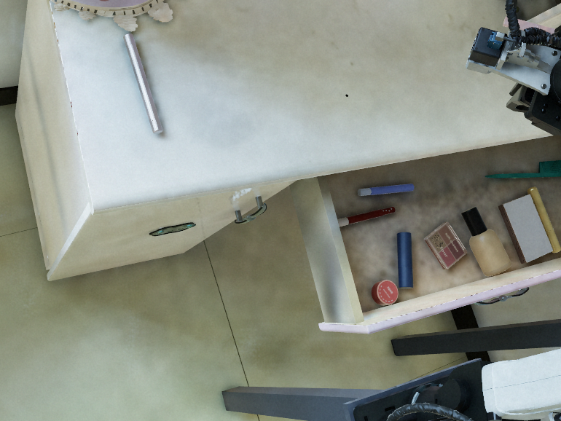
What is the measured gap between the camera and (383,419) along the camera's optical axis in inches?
31.78

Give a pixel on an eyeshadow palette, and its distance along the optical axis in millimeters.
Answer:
[449, 251], 1068 millimeters

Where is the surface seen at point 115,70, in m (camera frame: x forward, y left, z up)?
(0.789, 0.196, 0.166)

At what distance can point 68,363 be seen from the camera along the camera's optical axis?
4.546 feet

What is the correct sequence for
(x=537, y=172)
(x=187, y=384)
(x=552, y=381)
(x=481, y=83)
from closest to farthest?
(x=552, y=381), (x=481, y=83), (x=537, y=172), (x=187, y=384)

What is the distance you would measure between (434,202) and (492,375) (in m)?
0.44

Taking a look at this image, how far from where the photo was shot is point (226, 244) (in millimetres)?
1582

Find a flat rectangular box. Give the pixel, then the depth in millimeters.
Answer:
(527, 246), 1132 millimeters

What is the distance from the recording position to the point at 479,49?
699 millimetres

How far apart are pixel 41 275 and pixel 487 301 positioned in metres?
1.05

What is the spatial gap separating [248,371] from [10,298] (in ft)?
1.78

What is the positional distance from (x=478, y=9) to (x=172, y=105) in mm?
534

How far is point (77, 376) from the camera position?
1387 mm

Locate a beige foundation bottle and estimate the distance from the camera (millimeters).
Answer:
[490,247], 1066 millimeters

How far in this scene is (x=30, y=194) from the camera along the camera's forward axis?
4.689ft

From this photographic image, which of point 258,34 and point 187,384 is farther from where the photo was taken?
point 187,384

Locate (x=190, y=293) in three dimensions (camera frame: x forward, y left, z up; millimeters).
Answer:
(1521, 204, -187)

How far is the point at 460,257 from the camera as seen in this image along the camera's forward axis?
1074 millimetres

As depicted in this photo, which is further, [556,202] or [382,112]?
[556,202]

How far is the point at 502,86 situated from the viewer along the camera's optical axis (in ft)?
3.38
